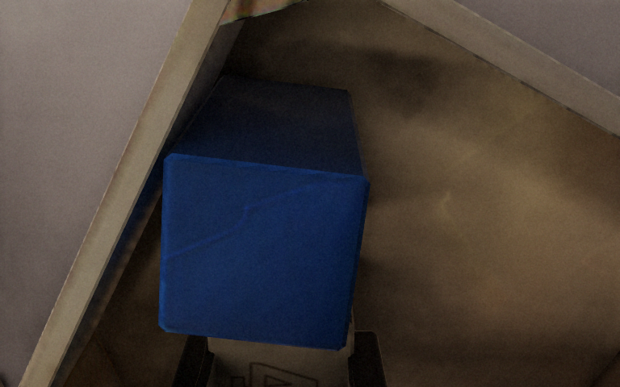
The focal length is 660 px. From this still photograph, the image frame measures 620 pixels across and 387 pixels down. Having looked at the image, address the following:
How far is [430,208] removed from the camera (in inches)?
6.16

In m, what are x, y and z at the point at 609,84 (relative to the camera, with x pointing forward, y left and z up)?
(0.150, -0.068, 0.025)

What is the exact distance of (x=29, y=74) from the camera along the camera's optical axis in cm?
15.0

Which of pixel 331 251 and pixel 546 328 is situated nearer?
pixel 331 251

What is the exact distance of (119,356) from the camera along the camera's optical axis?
172 mm

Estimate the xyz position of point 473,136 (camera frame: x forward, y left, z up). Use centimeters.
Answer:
(15.0, -3.7, 1.3)

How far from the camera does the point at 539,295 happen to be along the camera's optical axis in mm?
165

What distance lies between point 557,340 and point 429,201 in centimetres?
5.2

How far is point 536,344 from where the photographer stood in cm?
17.0

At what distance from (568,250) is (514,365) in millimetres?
35

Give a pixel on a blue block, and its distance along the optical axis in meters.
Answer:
(278, 196), 0.093 meters

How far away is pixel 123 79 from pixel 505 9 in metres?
0.09

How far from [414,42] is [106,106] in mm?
71

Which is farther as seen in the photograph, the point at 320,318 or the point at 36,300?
the point at 36,300

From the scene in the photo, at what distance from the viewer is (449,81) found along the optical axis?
146 millimetres

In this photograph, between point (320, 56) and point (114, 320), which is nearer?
point (320, 56)

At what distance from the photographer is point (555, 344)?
17.0cm

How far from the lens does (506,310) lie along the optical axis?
0.545 ft
